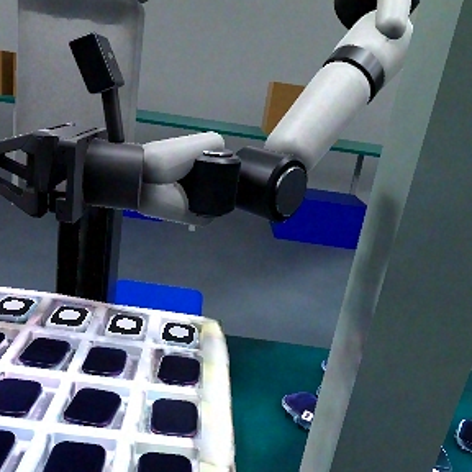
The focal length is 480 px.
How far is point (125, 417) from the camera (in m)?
0.358
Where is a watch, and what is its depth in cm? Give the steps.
Pixel: (58, 320)
Endpoints: (50, 315), (88, 321)
Size in the image = sqrt((88 - 50)^2 + (321 - 315)^2) = 38 px
Physical size: about 3.6 cm
Depth = focal length * physical size / size in the image = 480 * 3.6 / 38 = 45.5 cm
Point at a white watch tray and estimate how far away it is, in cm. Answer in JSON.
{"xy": [128, 428], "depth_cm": 34.6}
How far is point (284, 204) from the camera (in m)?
0.434
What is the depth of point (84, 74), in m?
0.363
